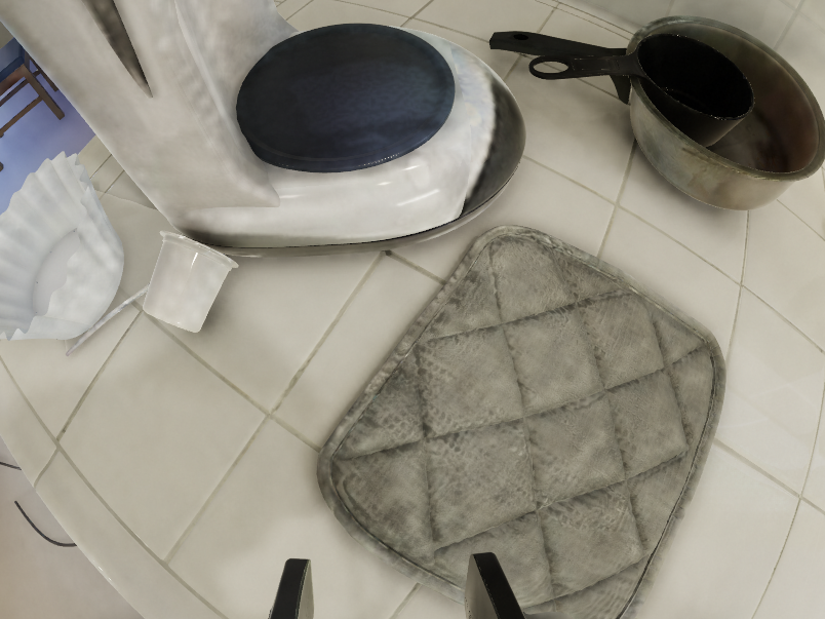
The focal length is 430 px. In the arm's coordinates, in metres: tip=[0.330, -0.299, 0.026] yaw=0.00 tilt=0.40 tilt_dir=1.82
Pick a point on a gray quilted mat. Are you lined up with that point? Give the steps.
Gray quilted mat: pixel (468, 438)
Where the gripper would land: (395, 534)
Error right in the image ≈ 0.036 m
Error up in the image ≈ 0.046 m
Image right, in the arm's axes = (cos(yaw), sin(yaw)) = (cos(0.00), sin(0.00)) = (1.000, 0.000)
Image up, in the arm's axes = (-sin(yaw), cos(yaw)) = (0.000, 1.000)
Move = error right × image right + error up × image up = 0.036 × (1.000, 0.000) + 0.046 × (0.000, 1.000) = (0.036, 0.046) m
New position = tip + move = (0.330, -0.299) + (0.036, 0.046) = (0.366, -0.253) m
Length of the move = √(0.036² + 0.046²) = 0.058 m
Lined up (within 0.02 m)? 0.058 ≥ 0.02, so no
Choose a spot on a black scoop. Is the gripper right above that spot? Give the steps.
Black scoop: pixel (682, 63)
Where the gripper would land: (395, 534)
Error right in the image ≈ 0.241 m
Error up in the image ≈ 0.287 m
Image right, in the arm's axes = (cos(yaw), sin(yaw)) = (cos(0.00), sin(0.00)) = (1.000, 0.000)
Image up, in the arm's axes = (-sin(yaw), cos(yaw)) = (0.000, 1.000)
Move = error right × image right + error up × image up = 0.241 × (1.000, 0.000) + 0.287 × (0.000, 1.000) = (0.241, 0.287) m
New position = tip + move = (0.330, -0.299) + (0.241, 0.287) = (0.571, -0.012) m
Length of the move = √(0.241² + 0.287²) = 0.375 m
Lined up (within 0.02 m)? 0.375 ≥ 0.02, so no
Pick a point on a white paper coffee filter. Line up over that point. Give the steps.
White paper coffee filter: pixel (47, 258)
Where the gripper would land: (395, 534)
Error right in the image ≈ -0.264 m
Error up in the image ≈ 0.166 m
Image right, in the arm's axes = (cos(yaw), sin(yaw)) = (cos(0.00), sin(0.00)) = (1.000, 0.000)
Image up, in the arm's axes = (-sin(yaw), cos(yaw)) = (0.000, 1.000)
Move = error right × image right + error up × image up = -0.264 × (1.000, 0.000) + 0.166 × (0.000, 1.000) = (-0.264, 0.166) m
New position = tip + move = (0.330, -0.299) + (-0.264, 0.166) = (0.066, -0.133) m
Length of the move = √((-0.264)² + 0.166²) = 0.312 m
Lined up to begin with (within 0.02 m)? 0.312 ≥ 0.02, so no
